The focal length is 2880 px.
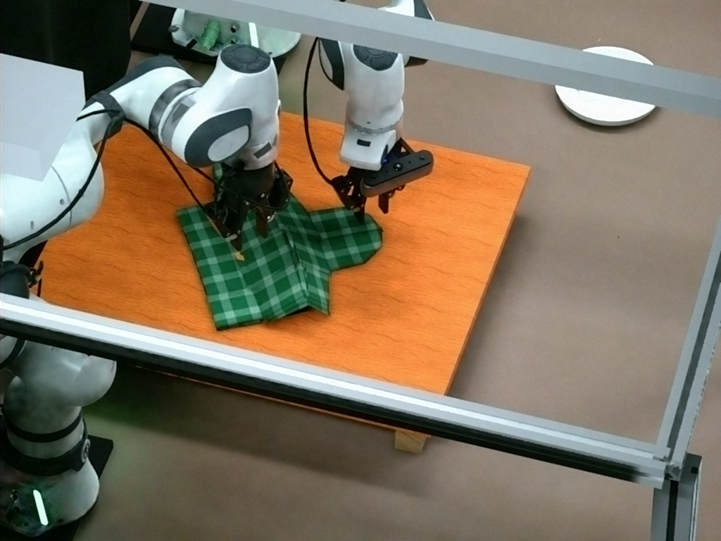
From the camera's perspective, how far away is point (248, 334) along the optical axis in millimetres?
4424

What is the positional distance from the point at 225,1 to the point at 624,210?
158.4 centimetres

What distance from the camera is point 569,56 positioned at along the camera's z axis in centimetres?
322.0

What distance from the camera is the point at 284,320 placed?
4444 mm

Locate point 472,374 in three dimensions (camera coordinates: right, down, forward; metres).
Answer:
(0.175, 0.162, 4.492)

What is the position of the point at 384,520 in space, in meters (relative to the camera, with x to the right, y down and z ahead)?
(0.035, 0.372, 4.294)

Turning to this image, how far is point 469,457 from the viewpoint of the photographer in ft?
14.361

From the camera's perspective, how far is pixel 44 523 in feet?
13.906

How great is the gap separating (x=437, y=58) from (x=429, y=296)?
4.137 ft

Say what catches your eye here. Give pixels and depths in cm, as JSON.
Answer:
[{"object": "white plate", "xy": [629, 115], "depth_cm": 488.8}]

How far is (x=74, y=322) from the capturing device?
115.57 inches

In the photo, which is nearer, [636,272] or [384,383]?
[384,383]

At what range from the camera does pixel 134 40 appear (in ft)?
16.361

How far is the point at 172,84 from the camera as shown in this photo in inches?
153.32

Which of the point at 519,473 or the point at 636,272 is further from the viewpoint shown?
the point at 636,272

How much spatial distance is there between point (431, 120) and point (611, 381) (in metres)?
0.643

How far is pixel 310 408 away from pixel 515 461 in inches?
12.98

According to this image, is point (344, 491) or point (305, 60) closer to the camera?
point (344, 491)
